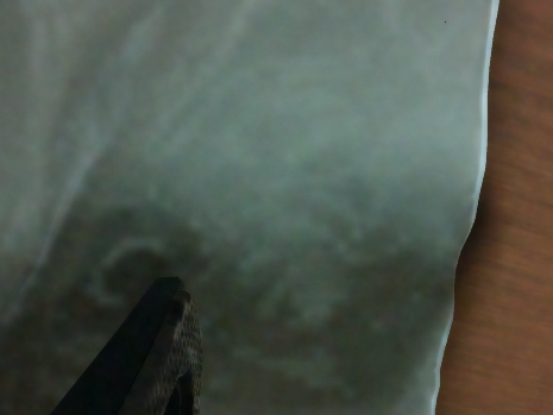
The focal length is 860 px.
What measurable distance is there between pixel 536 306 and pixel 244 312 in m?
0.060

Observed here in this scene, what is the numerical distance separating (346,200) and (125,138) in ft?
0.123

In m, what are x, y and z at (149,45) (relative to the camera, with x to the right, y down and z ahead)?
(-0.016, -0.020, 0.108)

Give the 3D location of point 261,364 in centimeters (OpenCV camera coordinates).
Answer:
(-0.3, 3.2, 17.6)

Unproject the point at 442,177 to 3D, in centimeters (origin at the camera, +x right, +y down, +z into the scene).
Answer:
(2.8, -0.5, 14.1)

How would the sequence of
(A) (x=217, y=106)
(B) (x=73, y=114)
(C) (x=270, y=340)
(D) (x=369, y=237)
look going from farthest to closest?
(C) (x=270, y=340) → (D) (x=369, y=237) → (A) (x=217, y=106) → (B) (x=73, y=114)

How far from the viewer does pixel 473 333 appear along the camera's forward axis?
0.179m

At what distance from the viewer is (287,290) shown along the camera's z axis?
163 mm

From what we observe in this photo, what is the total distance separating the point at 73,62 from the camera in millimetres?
95

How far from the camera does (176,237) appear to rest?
0.490ft

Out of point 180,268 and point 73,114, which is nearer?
point 73,114

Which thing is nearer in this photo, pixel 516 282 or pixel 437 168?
pixel 437 168

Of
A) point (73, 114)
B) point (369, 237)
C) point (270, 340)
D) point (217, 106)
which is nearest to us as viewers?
point (73, 114)

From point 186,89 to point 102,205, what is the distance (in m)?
0.028

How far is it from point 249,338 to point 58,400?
0.039 meters

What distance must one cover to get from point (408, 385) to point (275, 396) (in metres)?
0.029

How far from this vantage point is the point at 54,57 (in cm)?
9.3

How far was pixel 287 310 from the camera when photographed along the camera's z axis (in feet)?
0.542

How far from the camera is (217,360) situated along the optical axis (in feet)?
0.578

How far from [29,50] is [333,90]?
4.9 cm

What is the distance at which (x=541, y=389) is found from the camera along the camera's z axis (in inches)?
7.49

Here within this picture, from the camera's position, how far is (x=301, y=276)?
0.160m
